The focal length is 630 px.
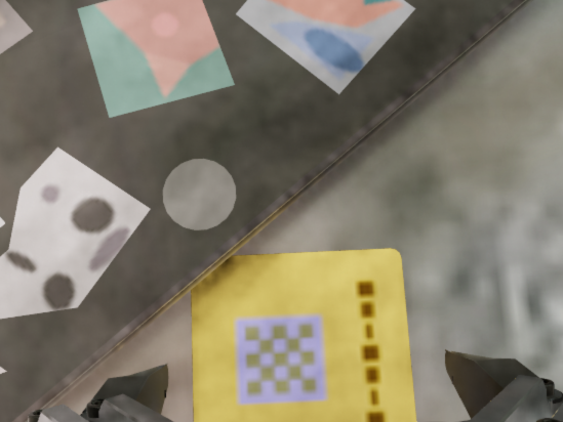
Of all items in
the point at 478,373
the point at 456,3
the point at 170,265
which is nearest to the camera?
the point at 478,373

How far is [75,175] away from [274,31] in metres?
0.090

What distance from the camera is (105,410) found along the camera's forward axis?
5.63 inches

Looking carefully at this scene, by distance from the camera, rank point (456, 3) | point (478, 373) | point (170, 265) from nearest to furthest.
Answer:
point (478, 373), point (170, 265), point (456, 3)

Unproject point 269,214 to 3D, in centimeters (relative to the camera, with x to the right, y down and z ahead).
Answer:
(-0.4, 0.1, 22.4)

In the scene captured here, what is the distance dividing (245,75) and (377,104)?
0.163 ft

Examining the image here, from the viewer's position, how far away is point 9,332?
0.699 feet

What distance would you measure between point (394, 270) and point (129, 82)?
123 mm

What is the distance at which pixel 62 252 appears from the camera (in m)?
0.218

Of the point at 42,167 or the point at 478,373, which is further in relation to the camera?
the point at 42,167

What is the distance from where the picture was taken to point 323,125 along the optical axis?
229 millimetres

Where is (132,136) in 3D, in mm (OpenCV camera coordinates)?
(-54, -27, 227)

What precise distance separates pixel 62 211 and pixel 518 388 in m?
0.157

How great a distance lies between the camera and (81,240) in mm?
219

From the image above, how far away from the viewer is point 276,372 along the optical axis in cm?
23.7

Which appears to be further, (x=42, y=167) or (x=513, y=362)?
(x=42, y=167)

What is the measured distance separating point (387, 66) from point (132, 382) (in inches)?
5.59

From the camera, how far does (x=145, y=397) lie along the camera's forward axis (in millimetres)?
177

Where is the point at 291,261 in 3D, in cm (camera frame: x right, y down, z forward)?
(0.4, 2.0, 24.5)

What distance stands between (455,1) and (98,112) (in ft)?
0.459

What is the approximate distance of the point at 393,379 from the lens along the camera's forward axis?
0.237 m

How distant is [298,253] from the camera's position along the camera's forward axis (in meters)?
0.246

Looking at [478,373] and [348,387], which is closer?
[478,373]
